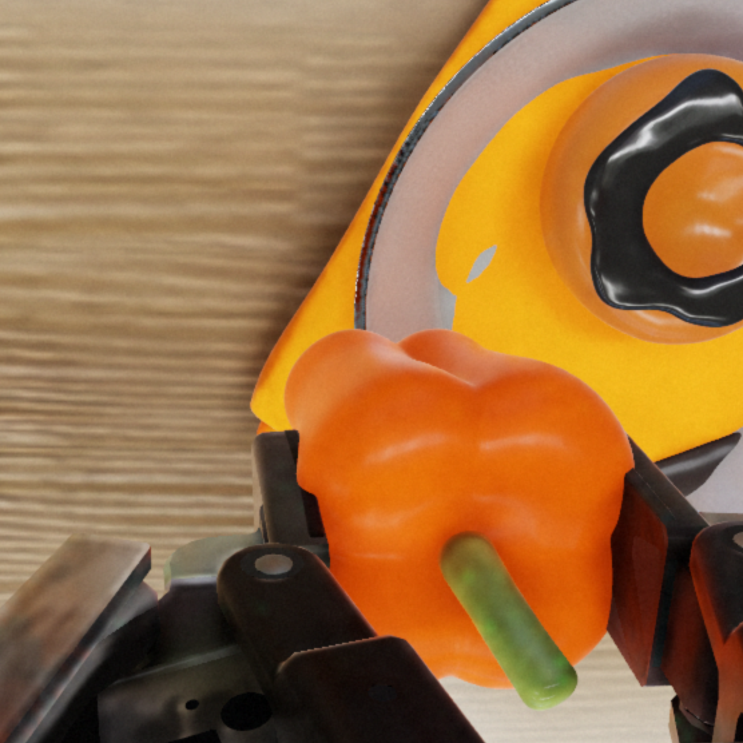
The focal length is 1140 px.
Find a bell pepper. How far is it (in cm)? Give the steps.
Position in the image: (441, 484)
Edge pixels: (298, 458), (611, 557)
Span in the image = sqrt((611 - 298)**2 + (557 - 458)**2) = 328 px
Actual span ~ 4.3 cm
Depth = focal length * actual span / span in the image = 1140 * 4.3 / 328 = 14.9 cm
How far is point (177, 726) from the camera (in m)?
0.118
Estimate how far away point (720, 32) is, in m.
0.238
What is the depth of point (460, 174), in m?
0.251
